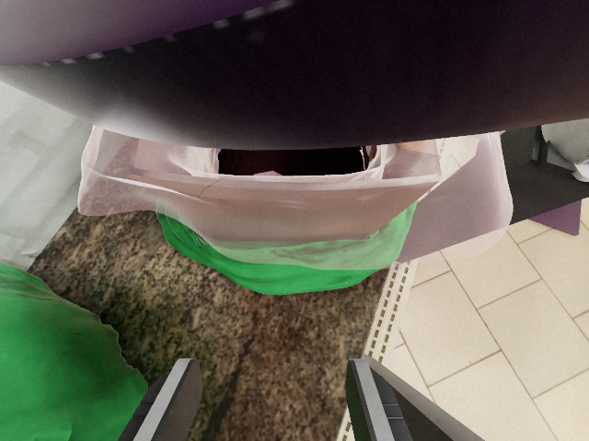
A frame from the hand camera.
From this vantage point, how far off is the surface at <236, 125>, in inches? 3.3
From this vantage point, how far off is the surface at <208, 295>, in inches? 14.0
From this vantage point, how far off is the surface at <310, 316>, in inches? 13.6
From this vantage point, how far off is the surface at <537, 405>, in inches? 42.0
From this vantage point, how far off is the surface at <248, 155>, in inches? 14.1
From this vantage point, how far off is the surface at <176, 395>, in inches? 3.2
